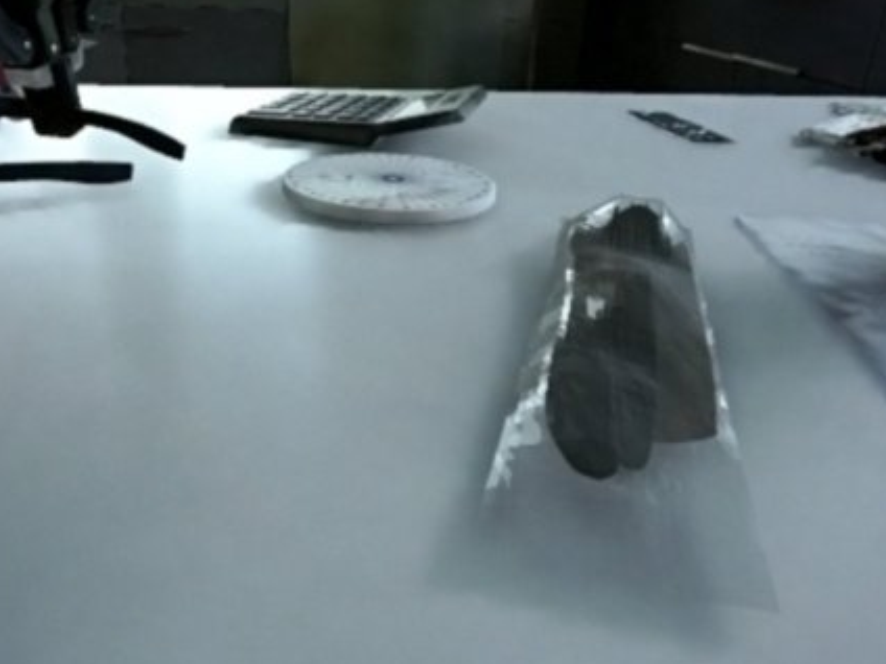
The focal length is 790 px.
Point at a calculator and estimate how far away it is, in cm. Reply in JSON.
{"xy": [347, 124], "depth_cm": 46.9}
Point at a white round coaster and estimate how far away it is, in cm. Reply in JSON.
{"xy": [360, 184], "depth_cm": 37.3}
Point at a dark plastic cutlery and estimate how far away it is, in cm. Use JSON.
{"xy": [621, 297], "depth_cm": 23.8}
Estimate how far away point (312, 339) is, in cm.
24.3
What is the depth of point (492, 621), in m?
0.144
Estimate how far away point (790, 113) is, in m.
0.678
